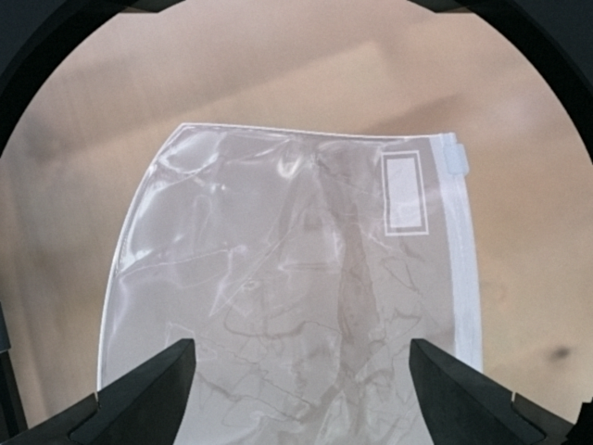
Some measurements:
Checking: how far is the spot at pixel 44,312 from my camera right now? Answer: 186 millimetres
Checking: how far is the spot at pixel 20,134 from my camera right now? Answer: 202 millimetres
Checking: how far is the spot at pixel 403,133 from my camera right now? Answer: 202 millimetres
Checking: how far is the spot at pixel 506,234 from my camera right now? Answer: 192 millimetres
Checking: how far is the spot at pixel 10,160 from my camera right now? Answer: 199 millimetres
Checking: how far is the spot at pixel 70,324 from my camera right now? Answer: 185 millimetres
